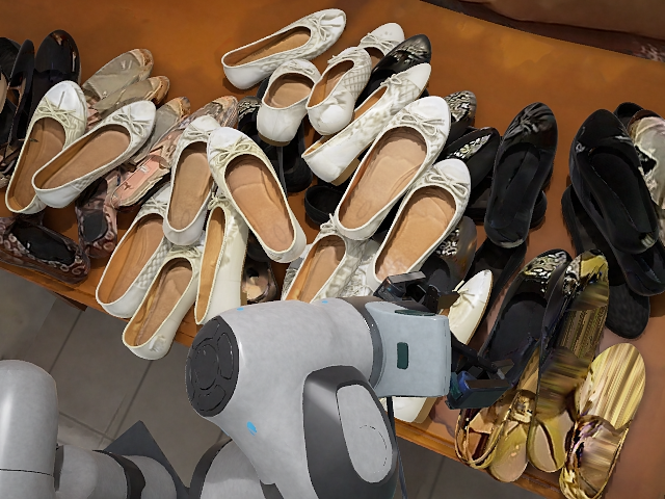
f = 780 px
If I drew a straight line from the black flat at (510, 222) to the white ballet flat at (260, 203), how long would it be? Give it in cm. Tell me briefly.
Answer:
It's about 36.9 cm.
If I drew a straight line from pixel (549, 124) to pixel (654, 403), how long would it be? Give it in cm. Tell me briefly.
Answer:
It's about 42.7 cm.
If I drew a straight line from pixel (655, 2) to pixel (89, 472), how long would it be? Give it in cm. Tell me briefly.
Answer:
It's about 101.4 cm.
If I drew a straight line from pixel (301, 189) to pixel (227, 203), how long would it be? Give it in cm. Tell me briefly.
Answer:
It's about 15.8 cm.
